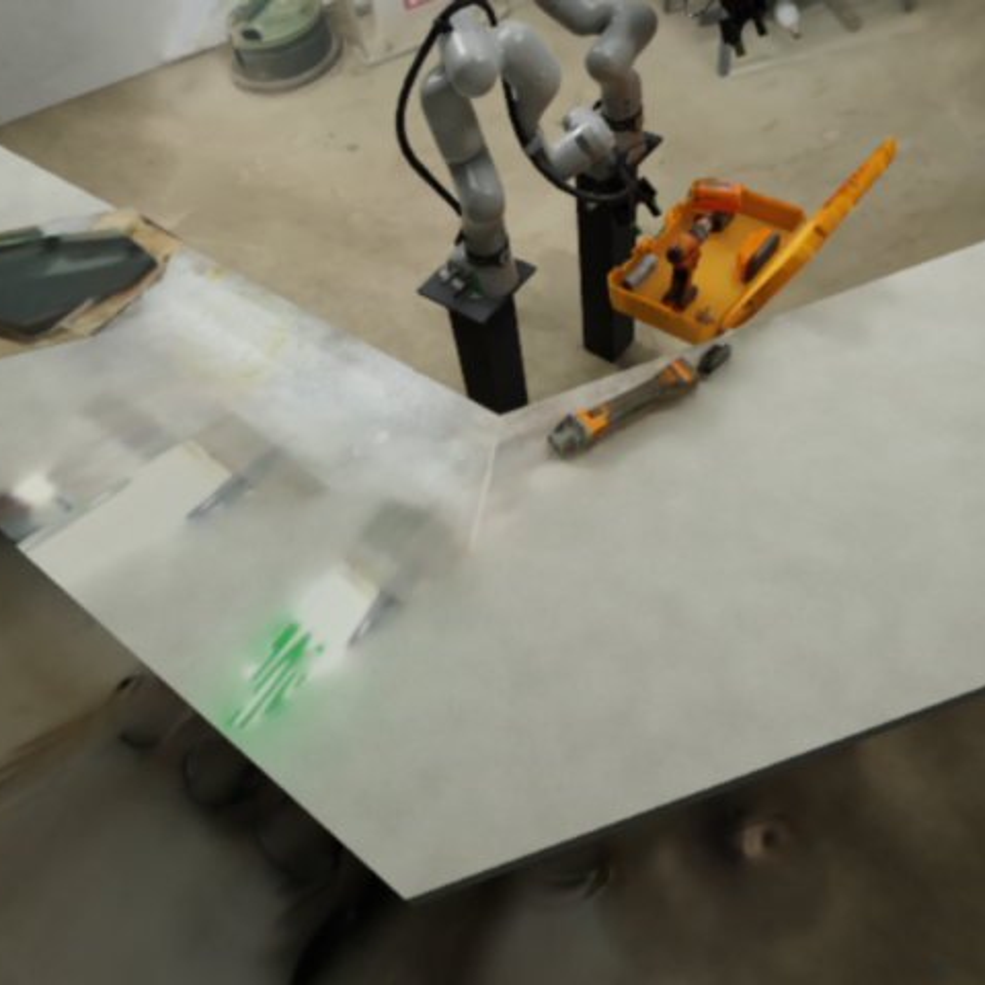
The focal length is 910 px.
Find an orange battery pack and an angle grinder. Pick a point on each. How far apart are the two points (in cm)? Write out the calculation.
Orange battery pack: pixel (729, 200), depth ≈ 244.5 cm
Angle grinder: pixel (598, 419), depth ≈ 191.8 cm
Gap in the image plane ≈ 78.1 cm
Depth gap = 244.5 - 191.8 = 52.7 cm
Straight-line distance = √(gap in the image plane² + depth gap²) = √(78.1² + 52.7²) = 94.2 cm
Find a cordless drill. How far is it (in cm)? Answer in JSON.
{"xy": [692, 237], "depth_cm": 226.8}
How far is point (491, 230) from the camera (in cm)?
227.2
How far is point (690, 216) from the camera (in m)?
2.602
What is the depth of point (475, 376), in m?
2.789
